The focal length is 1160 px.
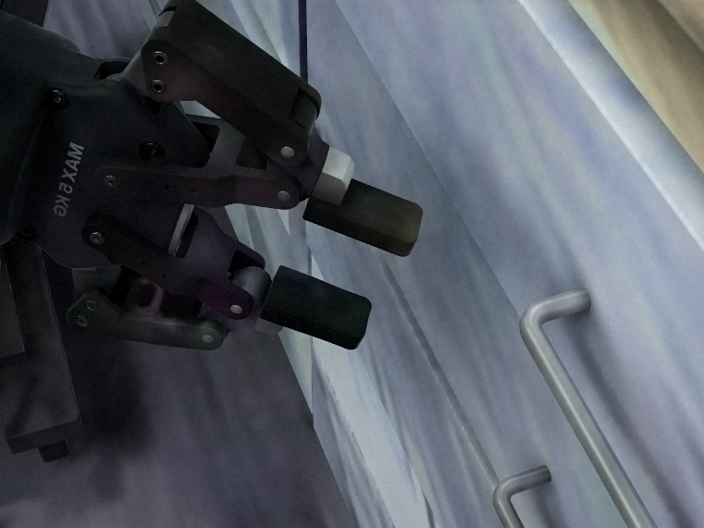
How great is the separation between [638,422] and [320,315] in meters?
0.118

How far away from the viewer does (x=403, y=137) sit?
60.0 cm

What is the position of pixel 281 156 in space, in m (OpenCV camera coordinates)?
(-0.022, -0.033, 0.360)

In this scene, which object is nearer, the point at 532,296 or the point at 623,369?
the point at 623,369

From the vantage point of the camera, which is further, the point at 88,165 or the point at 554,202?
the point at 554,202

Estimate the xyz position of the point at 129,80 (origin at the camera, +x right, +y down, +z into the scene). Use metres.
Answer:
(-0.069, -0.057, 0.357)

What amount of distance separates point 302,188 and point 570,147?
0.097m

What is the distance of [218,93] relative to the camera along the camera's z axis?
0.348 m

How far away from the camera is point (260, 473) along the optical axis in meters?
1.197

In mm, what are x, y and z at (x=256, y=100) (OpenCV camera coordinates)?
(-29, -49, 349)

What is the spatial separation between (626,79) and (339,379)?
0.573 m

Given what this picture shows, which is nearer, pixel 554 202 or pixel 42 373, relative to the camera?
pixel 554 202

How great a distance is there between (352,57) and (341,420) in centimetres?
39.9

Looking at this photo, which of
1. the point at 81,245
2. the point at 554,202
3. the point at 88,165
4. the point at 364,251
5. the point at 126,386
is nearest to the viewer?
the point at 88,165

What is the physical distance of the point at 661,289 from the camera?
14.59 inches

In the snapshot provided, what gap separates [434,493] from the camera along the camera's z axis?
729 millimetres

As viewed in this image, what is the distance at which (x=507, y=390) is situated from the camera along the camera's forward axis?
1.831 feet

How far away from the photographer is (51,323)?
1.188 meters

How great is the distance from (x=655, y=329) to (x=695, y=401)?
2.7 cm

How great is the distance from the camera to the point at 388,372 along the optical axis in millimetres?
754

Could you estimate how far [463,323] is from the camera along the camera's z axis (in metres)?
0.592

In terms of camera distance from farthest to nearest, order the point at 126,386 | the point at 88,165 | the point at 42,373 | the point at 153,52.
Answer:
the point at 126,386
the point at 42,373
the point at 88,165
the point at 153,52
